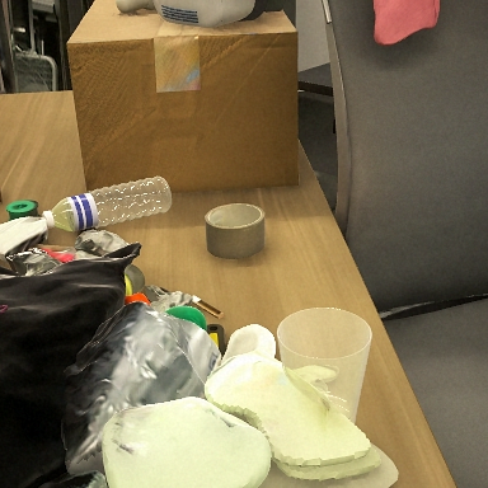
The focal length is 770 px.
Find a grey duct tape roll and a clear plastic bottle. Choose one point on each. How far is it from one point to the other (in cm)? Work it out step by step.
Grey duct tape roll: pixel (239, 231), depth ~ 106.8 cm
Clear plastic bottle: pixel (85, 207), depth ~ 114.9 cm
Difference across the image ~ 23.3 cm
Depth difference = 114.9 - 106.8 = 8.1 cm
Distance = sqrt(difference across the image**2 + depth difference**2) = sqrt(23.3**2 + 8.1**2) = 24.7 cm
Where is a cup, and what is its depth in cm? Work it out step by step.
Location: (320, 338)
Edges: (279, 353), (365, 370)
Size in the image = sqrt((365 - 279)**2 + (370 - 353)**2) = 88 px
Physical size ~ 8.1 cm
Depth = focal length * physical size / size in the image = 770 * 8.1 / 88 = 70.9 cm
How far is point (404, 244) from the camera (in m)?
1.23
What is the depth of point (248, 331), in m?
0.87
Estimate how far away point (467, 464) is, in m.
0.93
